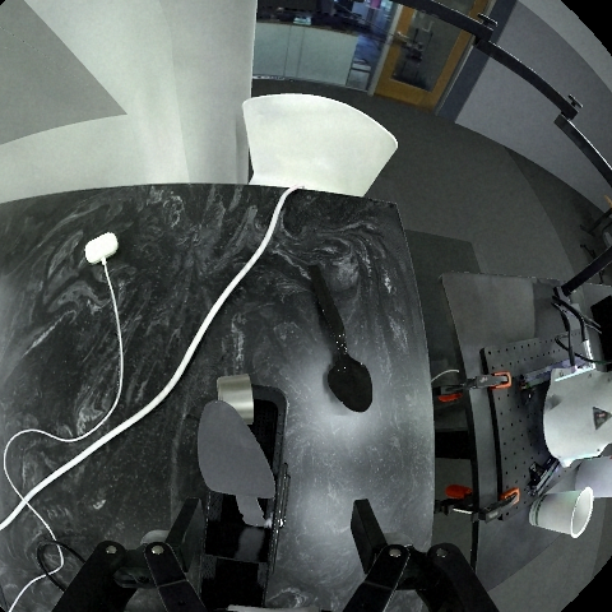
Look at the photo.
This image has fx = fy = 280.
Which is closer to the manipulator's fingertips, the thick white power cord @ x=274, y=216 or the spot at x=83, y=437? Answer: The spot at x=83, y=437
The gripper needs to line up with the black spoon @ x=353, y=395; what side-to-side move does that take? A rough figure will do. Don't use digits. Answer: Nine centimetres to the right
What is the lateral distance, with direction, from the gripper tips to the spot at x=334, y=551? A rough figure will do. Don't use digits. Answer: Seven centimetres to the right
Say whether the arm needs to shift left or right to align with the grey serving utensil @ x=241, y=462. Answer: Left
Relative to the gripper's current aim, how far over and up or down is the spot at x=240, y=584? A rough figure will do. Don't use digits. Answer: Five centimetres to the left; twenty-three centimetres down
Compute the up-down displacement of the spot at x=334, y=551 from the gripper's pointing axis in the gripper's frame. A rough figure will do. Don't use digits. Answer: Twenty-one centimetres down
